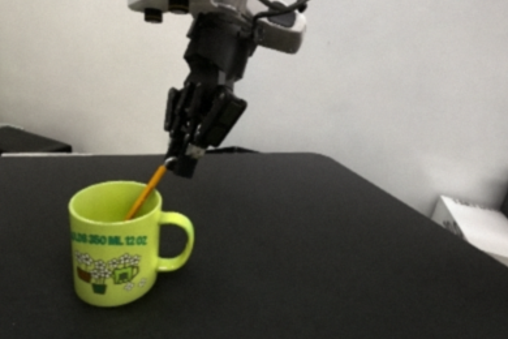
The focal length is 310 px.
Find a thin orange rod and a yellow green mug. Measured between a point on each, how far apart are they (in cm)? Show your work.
Thin orange rod: pixel (164, 166), depth ≈ 33.8 cm
Yellow green mug: pixel (130, 265), depth ≈ 29.3 cm
Gap across the image ≈ 9.3 cm
Depth gap = 33.8 − 29.3 = 4.5 cm
Straight-line distance = √(gap across the image² + depth gap²) = √(9.3² + 4.5²) = 10.3 cm
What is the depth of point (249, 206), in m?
0.522
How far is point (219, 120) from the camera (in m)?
0.307
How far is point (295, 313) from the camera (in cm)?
32.3
